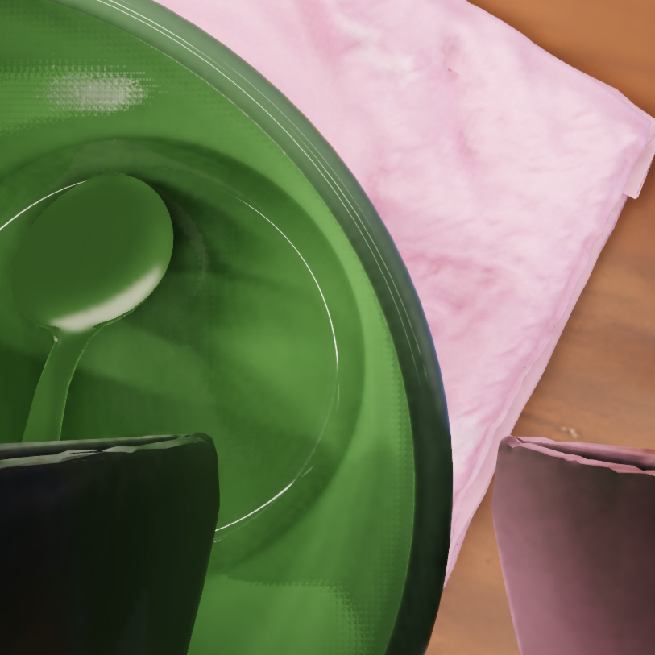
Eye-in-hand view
Operator: Camera-to-spot at pixel (536, 177) range, in cm? No need to be exact.
Robot: 17 centimeters
Operator: I want to know how far the spoon at (81, 283) is from the spot at pixel (119, 577). Answer in cm. No need to be exact.
Robot: 10 centimeters
Operator: Judge whether the spot at pixel (636, 117) lies more than 10 centimeters away from the camera. (yes/no)
Robot: yes
Operator: Need the farther of the spoon at (81, 283) and the spot at pixel (583, 321) from the camera.
Robot: the spot at pixel (583, 321)
Operator: Based on this photo, what's the distance between the spot at pixel (59, 248) and the spot at pixel (536, 177), in cm? No need to be exact.
Robot: 10 centimeters
Operator: Could you estimate how far the spot at pixel (59, 248) is from the camera, in cm? No need to be exact.
Robot: 16 centimeters
Operator: How far from the camera would you say the spot at pixel (119, 577) is, in cm? No need to be exact.
Robot: 6 centimeters
